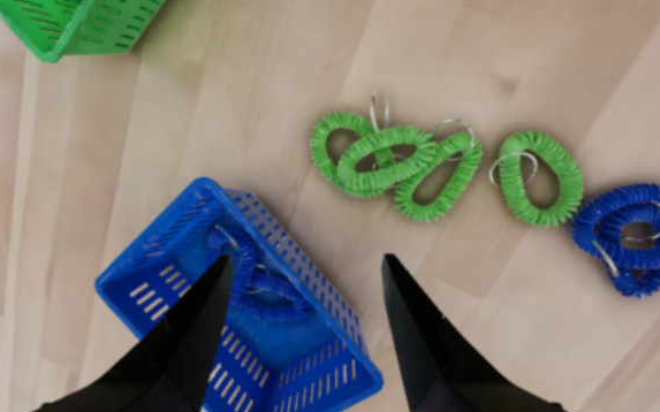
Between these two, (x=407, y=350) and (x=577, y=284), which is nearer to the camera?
(x=407, y=350)

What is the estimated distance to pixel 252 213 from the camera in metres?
0.180

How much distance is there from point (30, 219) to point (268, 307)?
0.229 m

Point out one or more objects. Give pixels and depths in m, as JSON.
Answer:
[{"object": "green ring", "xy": [513, 173], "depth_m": 0.177}, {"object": "blue bin", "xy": [272, 242], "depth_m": 0.174}]

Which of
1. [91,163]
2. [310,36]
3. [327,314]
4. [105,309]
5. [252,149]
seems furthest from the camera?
[105,309]

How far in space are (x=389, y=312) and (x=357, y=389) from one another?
87 mm

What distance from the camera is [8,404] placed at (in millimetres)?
314

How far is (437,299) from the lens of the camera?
214mm

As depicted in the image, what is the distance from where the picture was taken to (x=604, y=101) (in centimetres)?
17.3

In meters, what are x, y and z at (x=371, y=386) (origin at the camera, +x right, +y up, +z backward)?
(0.023, -0.101, -0.169)

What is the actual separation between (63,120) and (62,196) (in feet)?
0.209

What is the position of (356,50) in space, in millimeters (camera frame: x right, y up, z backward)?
(16, 96, -184)

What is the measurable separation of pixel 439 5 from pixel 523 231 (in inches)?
5.75

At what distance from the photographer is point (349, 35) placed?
0.598 ft

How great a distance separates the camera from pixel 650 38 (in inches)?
6.45

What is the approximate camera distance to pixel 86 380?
287 mm

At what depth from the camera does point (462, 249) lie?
0.204 metres

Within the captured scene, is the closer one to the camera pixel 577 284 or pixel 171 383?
pixel 171 383
